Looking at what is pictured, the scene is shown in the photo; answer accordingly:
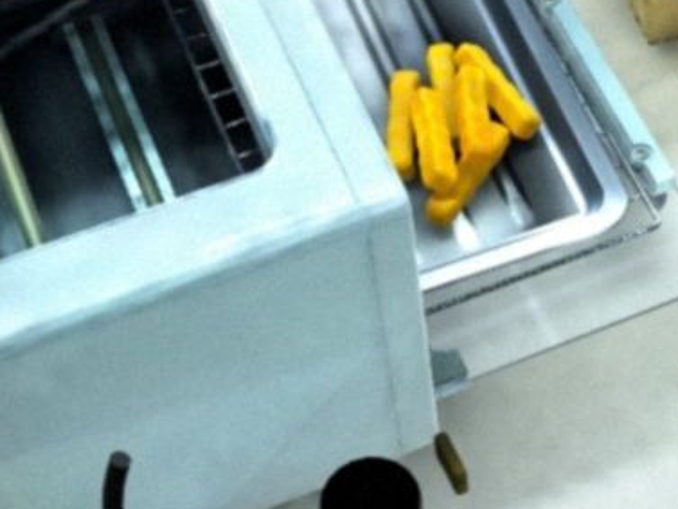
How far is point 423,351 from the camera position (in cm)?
80.6

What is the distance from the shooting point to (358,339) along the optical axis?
2.565 ft

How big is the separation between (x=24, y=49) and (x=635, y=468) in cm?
34.5

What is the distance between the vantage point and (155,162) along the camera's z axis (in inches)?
36.27

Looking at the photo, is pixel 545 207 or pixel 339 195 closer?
pixel 339 195

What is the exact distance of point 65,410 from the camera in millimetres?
750

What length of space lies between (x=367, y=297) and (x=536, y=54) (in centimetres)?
17.2

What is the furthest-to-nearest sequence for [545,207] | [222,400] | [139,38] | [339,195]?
[139,38] → [545,207] → [222,400] → [339,195]

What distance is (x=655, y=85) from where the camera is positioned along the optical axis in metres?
1.00

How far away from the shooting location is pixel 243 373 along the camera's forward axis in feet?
2.53

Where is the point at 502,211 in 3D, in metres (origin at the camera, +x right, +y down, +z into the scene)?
(0.067, -0.018, 0.850)

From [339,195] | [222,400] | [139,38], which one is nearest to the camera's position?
[339,195]

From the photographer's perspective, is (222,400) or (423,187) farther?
(423,187)

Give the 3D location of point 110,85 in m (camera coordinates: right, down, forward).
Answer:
(-0.105, -0.078, 0.957)

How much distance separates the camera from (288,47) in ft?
2.52

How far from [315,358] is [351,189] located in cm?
8.2

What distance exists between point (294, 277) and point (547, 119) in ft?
0.60

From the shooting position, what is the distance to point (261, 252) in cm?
72.0

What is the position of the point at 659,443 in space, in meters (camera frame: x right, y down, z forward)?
(0.137, 0.081, 0.891)

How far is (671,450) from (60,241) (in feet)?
0.98

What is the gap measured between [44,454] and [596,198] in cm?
24.5

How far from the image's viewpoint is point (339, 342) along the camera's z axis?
779 mm

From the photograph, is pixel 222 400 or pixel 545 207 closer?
pixel 222 400
